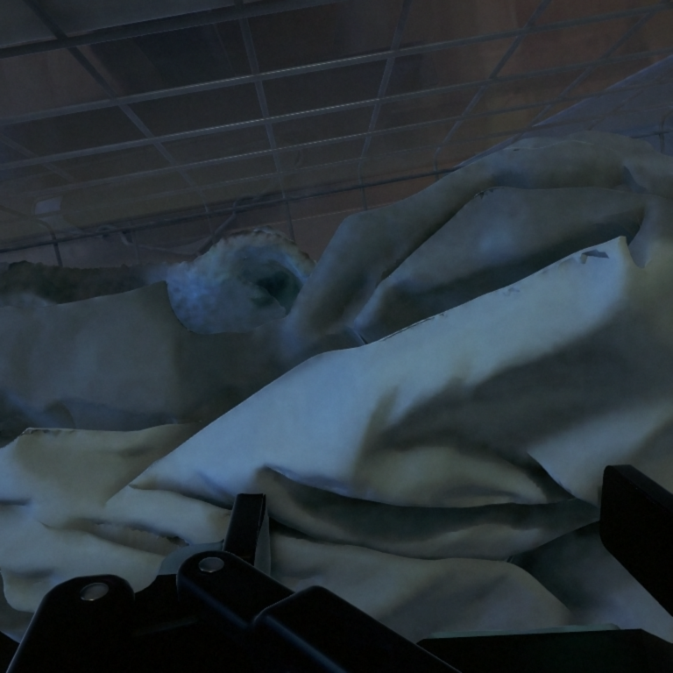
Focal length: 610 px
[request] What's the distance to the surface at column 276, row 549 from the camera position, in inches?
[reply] roughly 5.8 inches
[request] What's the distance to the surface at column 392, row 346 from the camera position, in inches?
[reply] roughly 5.6 inches
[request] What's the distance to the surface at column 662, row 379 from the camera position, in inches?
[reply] roughly 6.3 inches
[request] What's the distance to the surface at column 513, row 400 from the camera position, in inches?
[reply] roughly 5.8 inches
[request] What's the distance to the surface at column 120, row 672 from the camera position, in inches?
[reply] roughly 3.8 inches
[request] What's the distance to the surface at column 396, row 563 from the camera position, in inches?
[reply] roughly 6.2 inches
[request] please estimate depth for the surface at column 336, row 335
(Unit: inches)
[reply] roughly 7.2 inches
